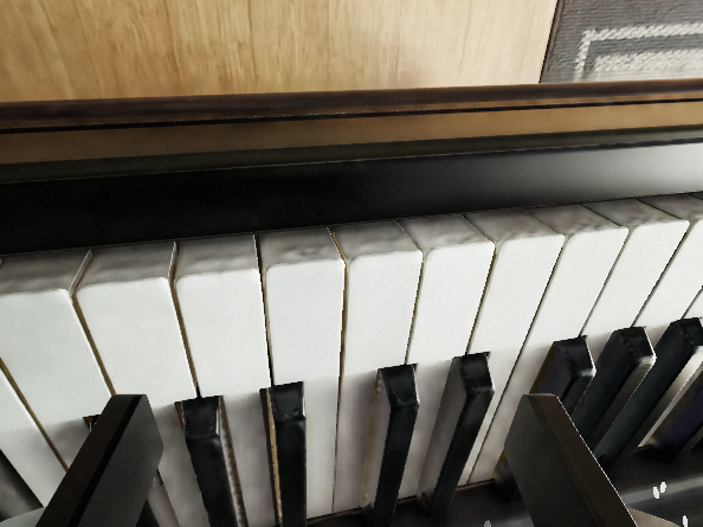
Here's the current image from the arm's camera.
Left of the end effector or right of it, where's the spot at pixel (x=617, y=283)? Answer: Pretty sure it's right.
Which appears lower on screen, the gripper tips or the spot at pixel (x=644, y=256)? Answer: In the frame, the gripper tips appear lower than the spot at pixel (x=644, y=256).
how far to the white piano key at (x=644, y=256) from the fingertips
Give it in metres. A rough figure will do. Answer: It's 0.12m.
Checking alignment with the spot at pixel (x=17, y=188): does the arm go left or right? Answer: Pretty sure it's left.
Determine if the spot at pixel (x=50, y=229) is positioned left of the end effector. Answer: Yes.
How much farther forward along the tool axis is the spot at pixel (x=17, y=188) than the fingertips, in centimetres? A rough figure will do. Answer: Approximately 2cm.
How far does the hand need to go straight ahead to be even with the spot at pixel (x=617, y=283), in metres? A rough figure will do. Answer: 0.04m along the approach axis.
